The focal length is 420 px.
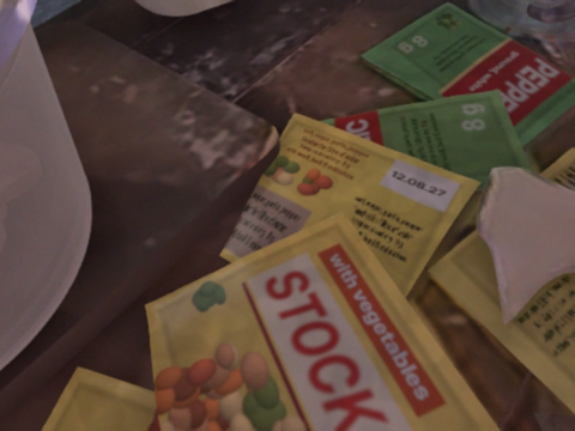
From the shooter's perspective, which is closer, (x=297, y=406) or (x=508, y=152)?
(x=297, y=406)

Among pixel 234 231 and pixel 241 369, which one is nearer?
pixel 241 369

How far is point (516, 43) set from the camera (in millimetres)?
203

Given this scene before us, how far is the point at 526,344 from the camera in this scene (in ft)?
0.417

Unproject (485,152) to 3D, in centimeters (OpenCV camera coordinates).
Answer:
(8.0, -2.5, 16.6)

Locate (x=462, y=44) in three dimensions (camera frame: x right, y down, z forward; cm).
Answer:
(8.8, -8.6, 20.8)

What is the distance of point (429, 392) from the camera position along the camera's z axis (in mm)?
120

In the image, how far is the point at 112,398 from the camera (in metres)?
0.133

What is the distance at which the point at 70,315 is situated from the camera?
14.1cm

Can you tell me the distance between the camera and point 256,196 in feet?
0.557

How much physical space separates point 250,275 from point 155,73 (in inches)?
5.01

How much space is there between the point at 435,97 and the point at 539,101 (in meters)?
0.044

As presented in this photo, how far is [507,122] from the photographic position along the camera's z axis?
0.570 feet

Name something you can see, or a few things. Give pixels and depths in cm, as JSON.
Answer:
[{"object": "green seasoning sachet", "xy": [536, 96], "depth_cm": 18.3}, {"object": "yellow sachet", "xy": [400, 193], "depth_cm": 16.0}]

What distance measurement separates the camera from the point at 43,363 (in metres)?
0.137

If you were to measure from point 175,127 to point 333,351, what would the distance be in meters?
0.120

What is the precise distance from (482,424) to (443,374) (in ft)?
0.051
